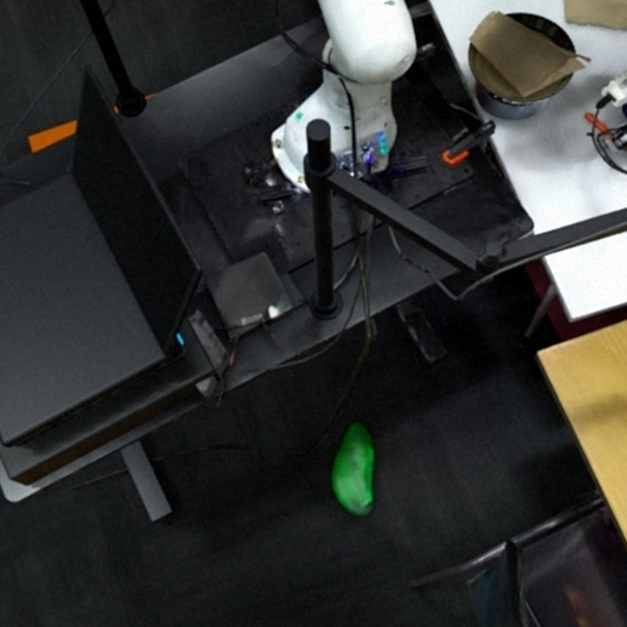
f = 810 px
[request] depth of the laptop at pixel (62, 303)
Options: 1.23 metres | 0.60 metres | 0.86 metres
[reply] 1.23 metres
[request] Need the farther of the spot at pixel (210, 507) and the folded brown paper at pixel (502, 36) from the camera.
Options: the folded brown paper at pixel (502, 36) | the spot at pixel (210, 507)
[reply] the spot at pixel (210, 507)
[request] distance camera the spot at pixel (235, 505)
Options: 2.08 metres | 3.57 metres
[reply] 2.08 metres
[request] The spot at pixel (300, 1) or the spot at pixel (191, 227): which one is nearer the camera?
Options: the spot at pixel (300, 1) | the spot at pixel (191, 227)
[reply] the spot at pixel (191, 227)
